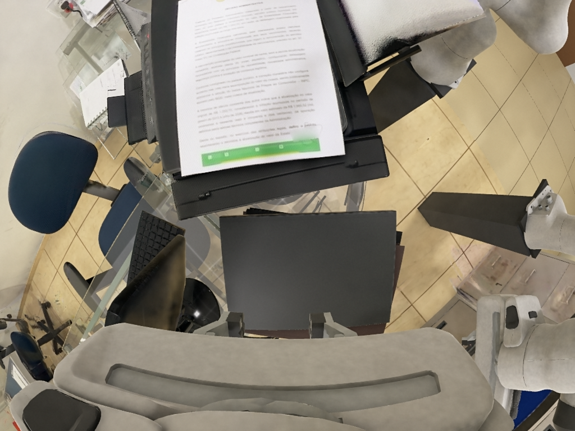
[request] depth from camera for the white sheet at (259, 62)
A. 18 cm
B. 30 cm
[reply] B
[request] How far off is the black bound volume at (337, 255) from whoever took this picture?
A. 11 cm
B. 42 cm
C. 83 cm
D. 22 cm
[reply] B
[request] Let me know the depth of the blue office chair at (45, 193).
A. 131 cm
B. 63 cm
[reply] B
